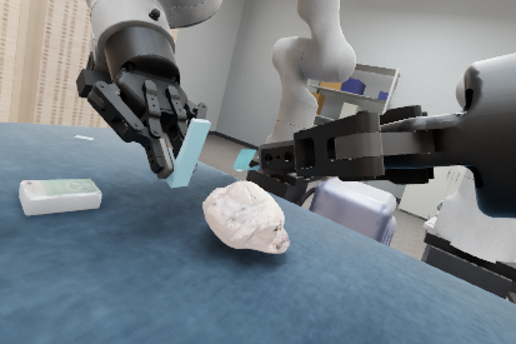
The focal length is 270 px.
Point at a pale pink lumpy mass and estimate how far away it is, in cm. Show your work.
Location: (254, 225)
Edge pixels: (211, 229), (282, 211)
Apparent span = sqrt((282 - 211)^2 + (229 - 211)^2) = 73 px
Real span ≈ 9.2 cm
Depth = focal length * real span / apparent span = 270 * 9.2 / 73 = 34.0 cm
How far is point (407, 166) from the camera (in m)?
0.117
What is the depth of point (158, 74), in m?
0.317
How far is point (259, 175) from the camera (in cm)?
78.2
